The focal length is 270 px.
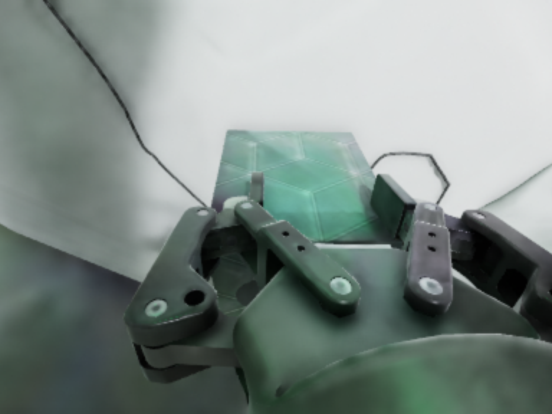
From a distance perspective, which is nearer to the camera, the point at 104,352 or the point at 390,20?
the point at 390,20

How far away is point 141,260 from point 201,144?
0.623 ft

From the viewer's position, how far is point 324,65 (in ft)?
0.717

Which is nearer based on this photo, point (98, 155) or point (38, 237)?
point (98, 155)

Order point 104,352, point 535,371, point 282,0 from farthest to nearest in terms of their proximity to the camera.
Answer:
point 104,352 → point 282,0 → point 535,371

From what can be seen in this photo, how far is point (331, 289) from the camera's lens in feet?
0.240

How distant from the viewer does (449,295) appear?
2.89 inches

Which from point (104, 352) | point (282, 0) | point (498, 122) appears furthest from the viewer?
point (104, 352)

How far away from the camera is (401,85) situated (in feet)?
0.758

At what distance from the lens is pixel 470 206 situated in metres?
0.317

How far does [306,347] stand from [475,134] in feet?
0.938

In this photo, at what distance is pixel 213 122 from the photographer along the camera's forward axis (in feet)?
0.796

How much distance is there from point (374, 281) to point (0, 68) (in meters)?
0.304

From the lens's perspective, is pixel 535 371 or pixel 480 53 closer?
pixel 535 371

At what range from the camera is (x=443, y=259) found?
0.086 m

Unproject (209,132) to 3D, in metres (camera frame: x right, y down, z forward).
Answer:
(-0.062, -0.068, 0.248)

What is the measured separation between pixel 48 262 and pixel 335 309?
0.399m

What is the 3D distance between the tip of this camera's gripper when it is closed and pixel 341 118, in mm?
104

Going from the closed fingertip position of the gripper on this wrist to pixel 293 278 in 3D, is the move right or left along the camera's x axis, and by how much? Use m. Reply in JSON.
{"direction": "left", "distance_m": 0.020}

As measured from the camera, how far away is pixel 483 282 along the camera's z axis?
0.115 meters

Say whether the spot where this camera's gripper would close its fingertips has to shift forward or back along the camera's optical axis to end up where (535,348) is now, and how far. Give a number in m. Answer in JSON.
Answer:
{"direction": "back", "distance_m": 0.131}

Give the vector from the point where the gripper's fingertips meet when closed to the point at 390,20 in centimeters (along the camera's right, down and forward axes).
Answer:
(5.9, -12.2, 3.2)

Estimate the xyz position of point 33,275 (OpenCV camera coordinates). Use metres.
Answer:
(-0.285, 0.080, 0.314)

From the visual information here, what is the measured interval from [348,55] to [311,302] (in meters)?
0.206

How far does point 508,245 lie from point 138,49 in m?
0.255

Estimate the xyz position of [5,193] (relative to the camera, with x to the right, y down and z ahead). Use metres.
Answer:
(-0.281, -0.014, 0.277)

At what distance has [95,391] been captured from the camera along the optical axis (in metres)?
0.286
